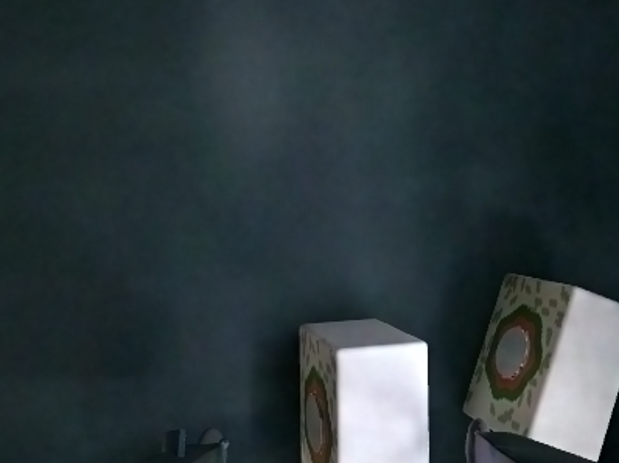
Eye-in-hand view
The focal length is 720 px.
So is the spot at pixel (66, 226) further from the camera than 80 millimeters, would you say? Yes
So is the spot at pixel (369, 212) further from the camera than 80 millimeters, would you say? Yes
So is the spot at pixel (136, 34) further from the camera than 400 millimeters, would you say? No
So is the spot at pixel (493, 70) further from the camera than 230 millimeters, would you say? No
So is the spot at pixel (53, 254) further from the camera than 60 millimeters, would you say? Yes
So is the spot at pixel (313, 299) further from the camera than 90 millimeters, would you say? Yes
